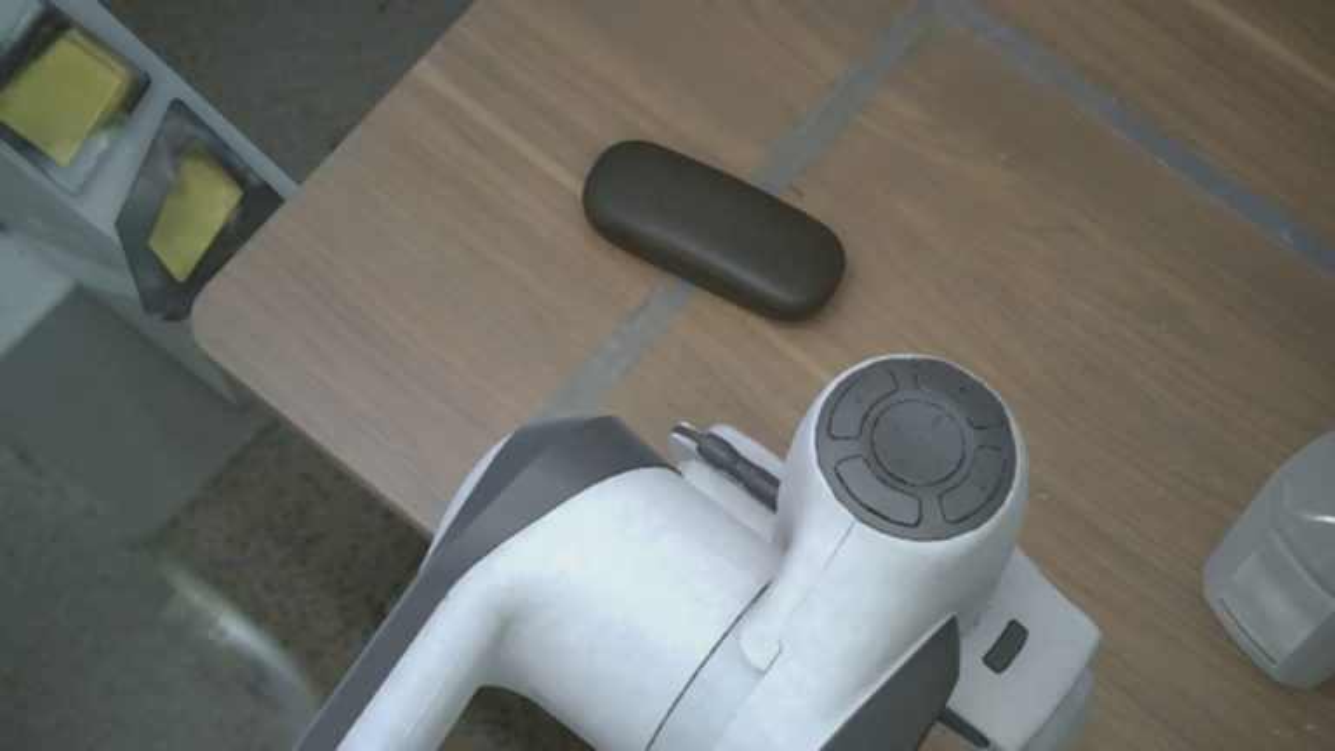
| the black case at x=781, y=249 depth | 4.8 ft |
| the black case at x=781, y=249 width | 0.2 ft |
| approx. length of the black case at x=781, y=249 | 0.5 ft |
